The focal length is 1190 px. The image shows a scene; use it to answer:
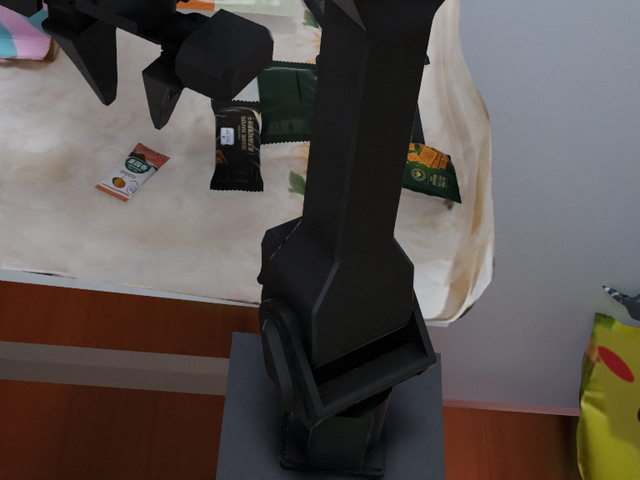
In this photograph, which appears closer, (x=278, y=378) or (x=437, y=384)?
(x=278, y=378)

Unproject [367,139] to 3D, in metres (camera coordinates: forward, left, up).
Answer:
(0.566, -0.022, 0.048)

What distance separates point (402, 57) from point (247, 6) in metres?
0.472

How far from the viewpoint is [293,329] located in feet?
2.124

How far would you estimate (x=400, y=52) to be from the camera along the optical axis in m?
0.537

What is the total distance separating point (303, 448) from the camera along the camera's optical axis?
72.4 cm

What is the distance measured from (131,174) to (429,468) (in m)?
0.306

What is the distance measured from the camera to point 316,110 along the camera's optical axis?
58.0 centimetres

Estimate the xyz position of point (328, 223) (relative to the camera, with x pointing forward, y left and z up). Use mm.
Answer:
(610, -4, 8)

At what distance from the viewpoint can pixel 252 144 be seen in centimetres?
89.7

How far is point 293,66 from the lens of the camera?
970 millimetres

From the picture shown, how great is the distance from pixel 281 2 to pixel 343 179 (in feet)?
1.469

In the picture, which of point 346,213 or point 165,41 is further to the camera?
point 165,41

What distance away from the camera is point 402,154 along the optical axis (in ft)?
1.936

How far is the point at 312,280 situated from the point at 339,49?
0.141m

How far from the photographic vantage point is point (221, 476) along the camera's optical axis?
716 millimetres

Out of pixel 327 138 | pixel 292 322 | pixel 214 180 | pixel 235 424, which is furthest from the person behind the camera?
pixel 214 180

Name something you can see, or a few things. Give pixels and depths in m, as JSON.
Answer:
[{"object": "black cracker packet", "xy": [242, 168], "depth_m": 0.875}, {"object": "small snack packet", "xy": [132, 181], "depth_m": 0.859}]
